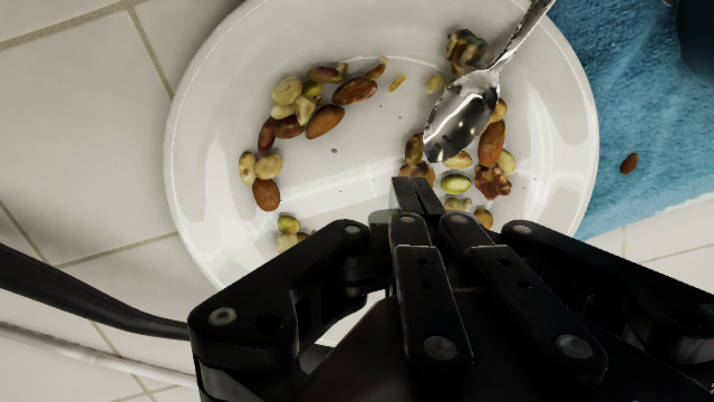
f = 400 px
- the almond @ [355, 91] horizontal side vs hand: Left.
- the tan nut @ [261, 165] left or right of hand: Left.
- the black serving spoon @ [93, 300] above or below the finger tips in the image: Below.
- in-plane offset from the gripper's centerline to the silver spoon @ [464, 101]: 3.3 centimeters right and 3.4 centimeters up.
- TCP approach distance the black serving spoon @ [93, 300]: 1.4 centimeters.
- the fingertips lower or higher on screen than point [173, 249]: Higher.
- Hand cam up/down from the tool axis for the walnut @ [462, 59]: Up.
